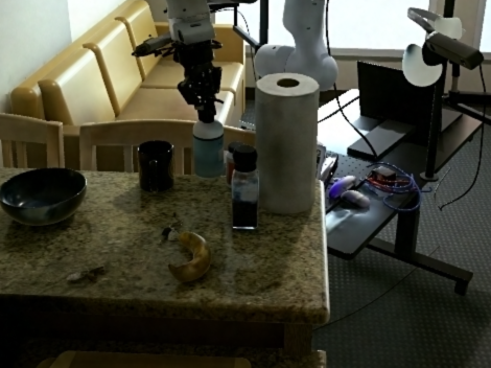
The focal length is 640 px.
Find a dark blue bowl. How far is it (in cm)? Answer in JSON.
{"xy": [19, 194], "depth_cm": 142.3}
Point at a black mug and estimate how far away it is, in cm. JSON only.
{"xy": [148, 162], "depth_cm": 146.7}
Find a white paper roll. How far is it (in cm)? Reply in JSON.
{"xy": [297, 167], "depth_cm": 137.5}
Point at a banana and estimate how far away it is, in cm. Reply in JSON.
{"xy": [186, 270], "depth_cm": 116.8}
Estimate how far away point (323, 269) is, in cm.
123.2
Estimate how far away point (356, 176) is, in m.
2.053
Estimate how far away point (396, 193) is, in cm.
194.7
